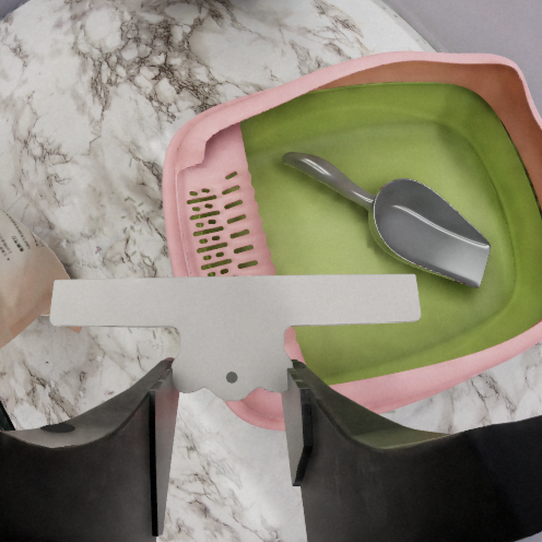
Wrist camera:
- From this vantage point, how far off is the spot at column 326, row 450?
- 8.3 cm
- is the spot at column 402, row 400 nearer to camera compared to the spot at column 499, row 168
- yep
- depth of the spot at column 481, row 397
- 34.9 cm
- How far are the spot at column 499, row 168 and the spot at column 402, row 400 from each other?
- 27.6 cm
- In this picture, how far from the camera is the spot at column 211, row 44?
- 39.5 cm
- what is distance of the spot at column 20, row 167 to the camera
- 36.3 cm
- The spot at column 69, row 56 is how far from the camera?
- 38.8 cm
